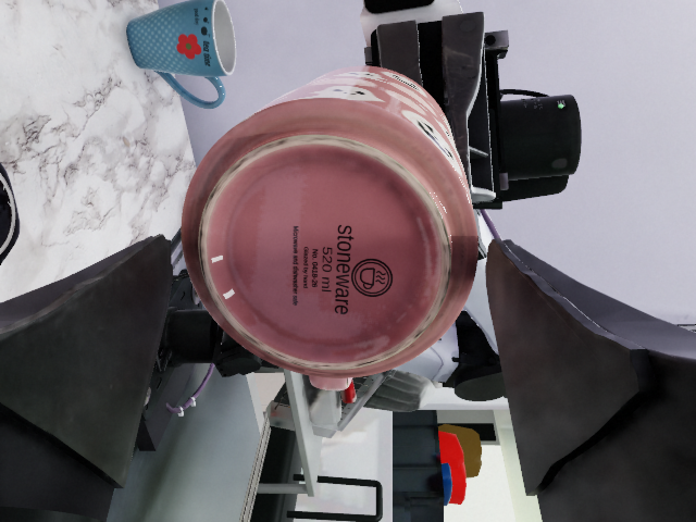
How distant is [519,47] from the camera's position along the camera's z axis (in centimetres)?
73.2

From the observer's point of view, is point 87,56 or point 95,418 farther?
point 87,56

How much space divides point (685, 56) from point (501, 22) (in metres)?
0.250

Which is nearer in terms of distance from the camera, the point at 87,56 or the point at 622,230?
the point at 87,56

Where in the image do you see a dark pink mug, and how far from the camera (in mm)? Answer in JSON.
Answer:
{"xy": [319, 232], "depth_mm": 152}

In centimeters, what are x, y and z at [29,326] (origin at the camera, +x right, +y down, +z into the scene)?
(-5.2, 1.1, 8.8)

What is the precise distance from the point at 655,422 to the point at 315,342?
0.105 m

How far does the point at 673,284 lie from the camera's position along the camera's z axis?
0.912 m

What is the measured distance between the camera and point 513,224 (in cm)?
87.5

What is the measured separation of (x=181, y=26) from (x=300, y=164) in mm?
522

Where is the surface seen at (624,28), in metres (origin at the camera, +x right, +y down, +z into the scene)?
(0.362, -0.304, 0.712)

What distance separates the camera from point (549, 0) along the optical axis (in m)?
0.700

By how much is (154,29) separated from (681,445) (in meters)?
0.642

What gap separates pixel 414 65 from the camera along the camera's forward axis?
0.921ft

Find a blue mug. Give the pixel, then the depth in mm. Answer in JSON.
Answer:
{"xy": [187, 24], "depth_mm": 583}

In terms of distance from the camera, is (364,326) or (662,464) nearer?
(662,464)

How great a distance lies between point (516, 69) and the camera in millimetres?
748

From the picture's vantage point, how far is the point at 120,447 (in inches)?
4.85

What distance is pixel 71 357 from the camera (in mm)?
101
